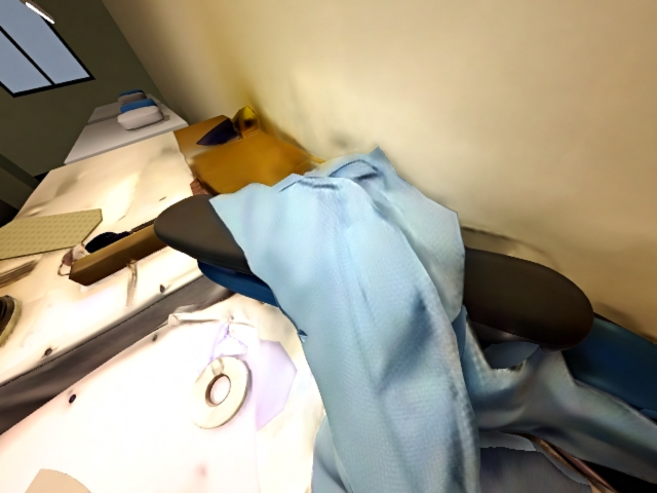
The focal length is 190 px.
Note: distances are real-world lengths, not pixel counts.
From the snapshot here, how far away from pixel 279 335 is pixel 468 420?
28.9 cm

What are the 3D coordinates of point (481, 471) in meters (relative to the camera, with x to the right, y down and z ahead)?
(0.117, 0.171, 0.146)

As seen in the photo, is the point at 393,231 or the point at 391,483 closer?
the point at 391,483

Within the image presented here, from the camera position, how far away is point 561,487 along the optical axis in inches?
7.16

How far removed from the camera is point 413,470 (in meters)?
0.12

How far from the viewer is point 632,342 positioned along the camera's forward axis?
21.9 cm

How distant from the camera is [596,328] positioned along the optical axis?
231 mm

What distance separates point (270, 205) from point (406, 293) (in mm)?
268

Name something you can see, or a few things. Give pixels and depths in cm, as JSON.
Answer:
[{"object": "light blue cloth", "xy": [348, 306], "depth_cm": 17.2}, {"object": "white tape roll", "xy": [236, 376], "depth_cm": 31.4}, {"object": "rectangular block", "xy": [132, 244], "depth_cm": 46.0}]

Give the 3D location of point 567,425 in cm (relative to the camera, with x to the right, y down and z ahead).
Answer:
(26.3, 19.8, 21.1)

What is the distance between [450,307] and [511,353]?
75 millimetres

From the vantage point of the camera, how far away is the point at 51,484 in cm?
27.0

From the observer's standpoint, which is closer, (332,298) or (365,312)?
(365,312)

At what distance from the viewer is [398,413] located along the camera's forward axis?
0.428 ft

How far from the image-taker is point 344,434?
13.9 cm

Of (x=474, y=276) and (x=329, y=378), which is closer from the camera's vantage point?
(x=329, y=378)

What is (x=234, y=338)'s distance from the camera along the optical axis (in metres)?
0.37

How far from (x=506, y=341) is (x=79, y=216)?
1.16 metres
